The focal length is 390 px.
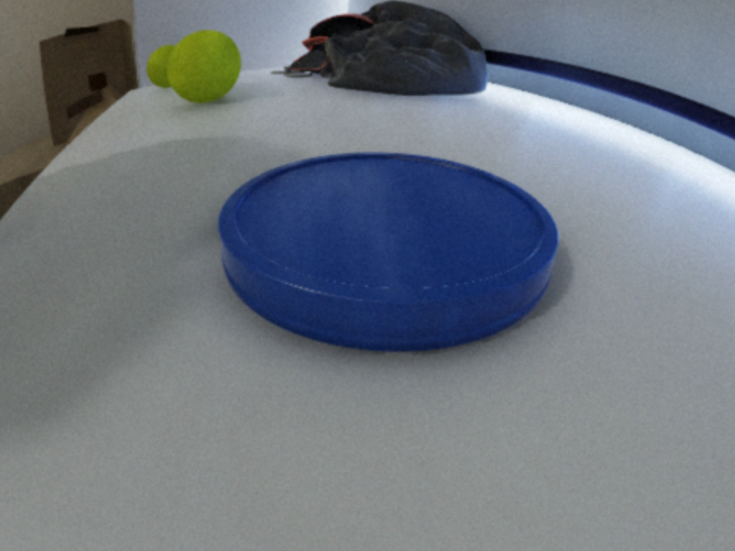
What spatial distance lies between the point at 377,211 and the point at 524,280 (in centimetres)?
3.7

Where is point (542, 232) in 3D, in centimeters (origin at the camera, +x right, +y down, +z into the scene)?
(3.7, -0.9, 7.8)

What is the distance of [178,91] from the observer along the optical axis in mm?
278

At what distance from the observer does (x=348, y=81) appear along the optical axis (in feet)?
1.074

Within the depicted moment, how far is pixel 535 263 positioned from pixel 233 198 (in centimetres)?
6.8

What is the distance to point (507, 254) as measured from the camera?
7.2cm

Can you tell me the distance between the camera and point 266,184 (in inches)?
3.92

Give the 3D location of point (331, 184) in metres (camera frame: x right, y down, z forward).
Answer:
(-0.009, -0.023, 0.099)

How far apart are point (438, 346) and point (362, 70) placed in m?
0.319

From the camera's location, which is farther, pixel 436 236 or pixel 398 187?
pixel 398 187

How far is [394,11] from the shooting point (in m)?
0.436

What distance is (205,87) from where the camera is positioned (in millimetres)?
275

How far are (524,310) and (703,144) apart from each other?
0.392m

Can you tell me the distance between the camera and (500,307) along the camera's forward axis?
6.3 centimetres

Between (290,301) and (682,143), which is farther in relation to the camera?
(682,143)

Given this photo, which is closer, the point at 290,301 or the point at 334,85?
the point at 290,301

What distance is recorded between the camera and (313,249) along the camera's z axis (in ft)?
0.234
